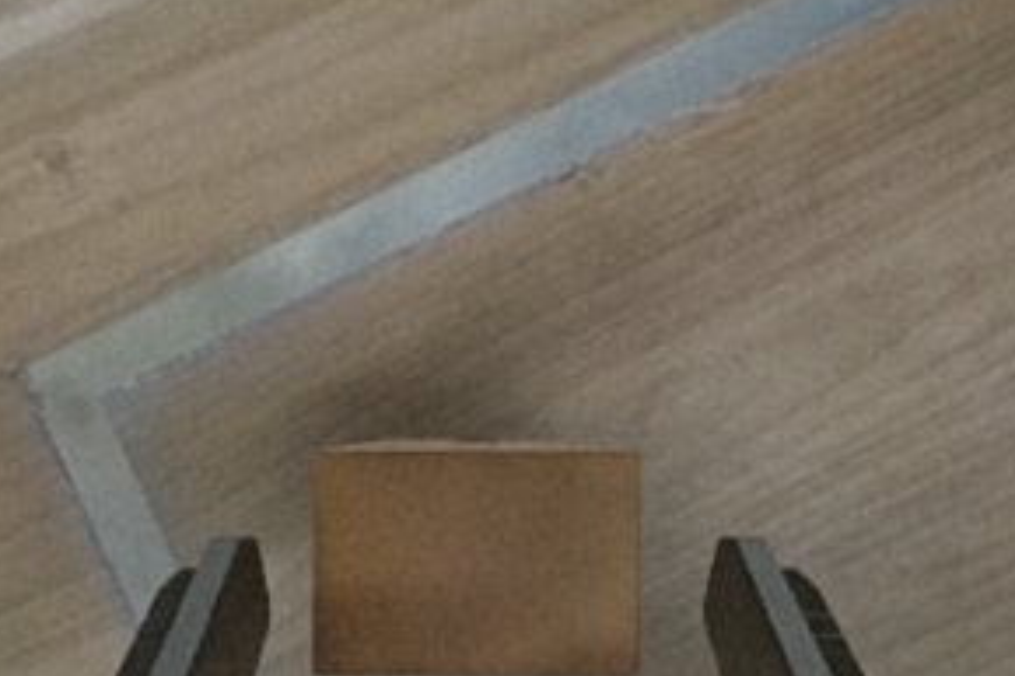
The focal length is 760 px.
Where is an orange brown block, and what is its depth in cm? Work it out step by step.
Location: (446, 572)
Edge pixels: (311, 558), (639, 558)
Span in the image = 639 − 311 = 328 px
Physical span ≈ 5.4 cm
Depth = focal length × physical span ÷ span in the image = 760 × 5.4 ÷ 328 = 12.5 cm
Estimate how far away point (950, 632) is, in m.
0.228
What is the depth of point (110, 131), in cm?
22.4
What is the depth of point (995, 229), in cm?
22.7
